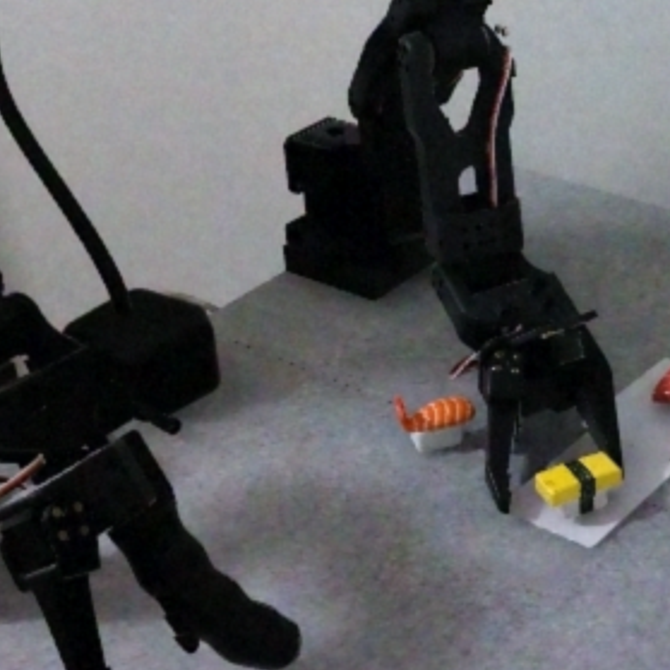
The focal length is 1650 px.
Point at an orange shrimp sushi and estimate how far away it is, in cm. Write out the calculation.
Pixel: (440, 426)
Edges: (401, 423), (465, 423)
Span in the image = 465 - 401 = 64 px
Actual span ≈ 3.6 cm
Distance = focal length × actual span / span in the image = 1650 × 3.6 / 64 = 92.8 cm
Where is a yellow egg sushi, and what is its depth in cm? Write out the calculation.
Pixel: (577, 483)
Edges: (545, 499), (619, 470)
Span in the image = √((619 - 545)² + (499 - 470)²) = 79 px
Actual span ≈ 4.3 cm
Distance = focal length × actual span / span in the image = 1650 × 4.3 / 79 = 89.8 cm
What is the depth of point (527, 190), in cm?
121.0
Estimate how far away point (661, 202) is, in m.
1.201
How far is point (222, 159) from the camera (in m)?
1.472
